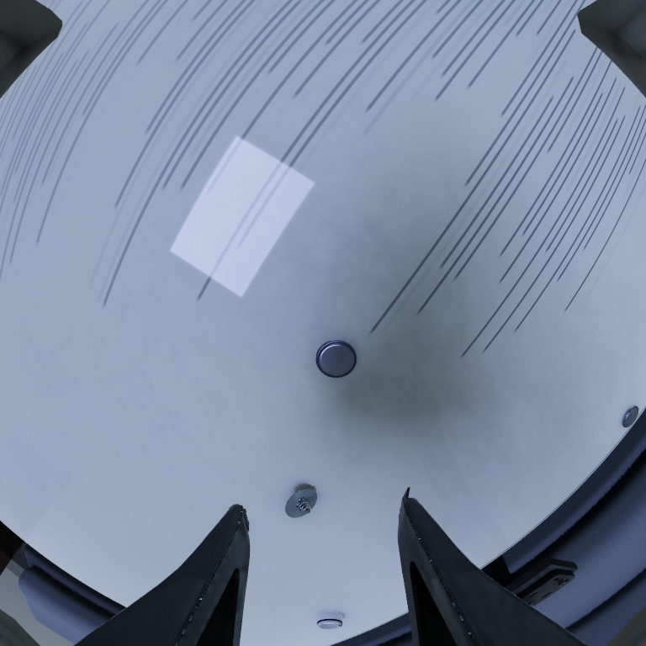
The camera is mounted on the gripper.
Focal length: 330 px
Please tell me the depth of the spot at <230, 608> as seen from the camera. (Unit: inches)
Around 2.6 inches.
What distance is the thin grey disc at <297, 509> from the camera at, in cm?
Roughly 18.3 centimeters from the viewpoint.
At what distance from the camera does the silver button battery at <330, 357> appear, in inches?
That's 6.2 inches.
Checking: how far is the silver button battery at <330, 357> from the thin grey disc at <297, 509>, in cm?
Close to 10.4 centimeters.
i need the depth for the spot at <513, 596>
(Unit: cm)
The camera is 4.1 centimeters from the spot at <513, 596>.
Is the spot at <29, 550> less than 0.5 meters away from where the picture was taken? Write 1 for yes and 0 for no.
0
